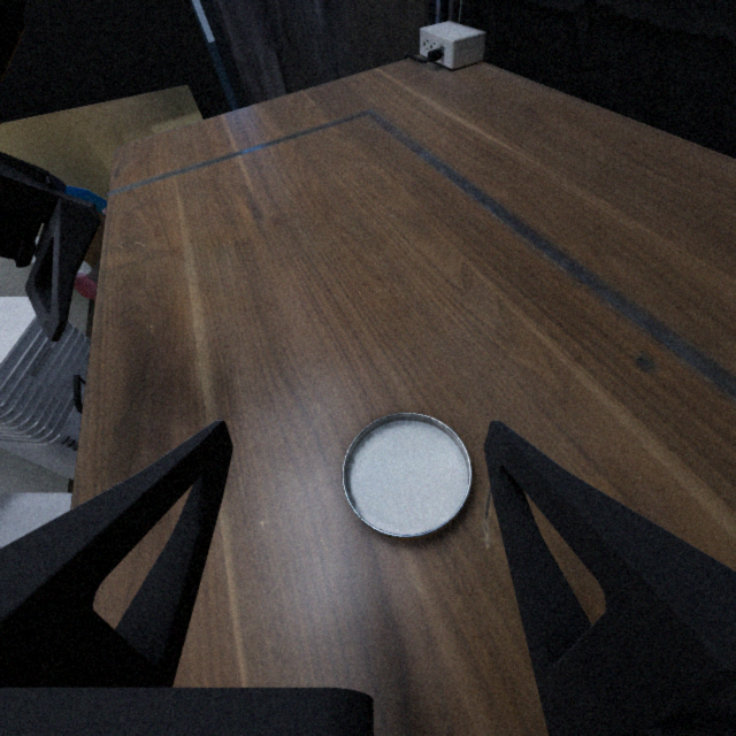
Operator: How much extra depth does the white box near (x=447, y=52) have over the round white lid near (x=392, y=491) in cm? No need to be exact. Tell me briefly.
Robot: Close to 45 cm.
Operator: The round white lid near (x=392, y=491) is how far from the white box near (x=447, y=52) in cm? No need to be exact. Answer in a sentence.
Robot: The distance is about 83 cm.
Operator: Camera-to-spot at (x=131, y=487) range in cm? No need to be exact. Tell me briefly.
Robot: 8 cm or so.
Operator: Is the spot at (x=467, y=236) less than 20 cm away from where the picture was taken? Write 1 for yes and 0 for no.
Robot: 0
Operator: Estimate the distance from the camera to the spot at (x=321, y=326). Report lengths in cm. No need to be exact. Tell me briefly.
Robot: Close to 34 cm.
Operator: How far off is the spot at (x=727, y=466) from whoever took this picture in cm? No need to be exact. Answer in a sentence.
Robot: That's 22 cm.
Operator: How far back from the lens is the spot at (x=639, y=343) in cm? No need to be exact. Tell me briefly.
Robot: Approximately 28 cm.
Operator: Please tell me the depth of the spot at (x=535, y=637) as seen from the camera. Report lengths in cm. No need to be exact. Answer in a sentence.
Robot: I'd say 9 cm.
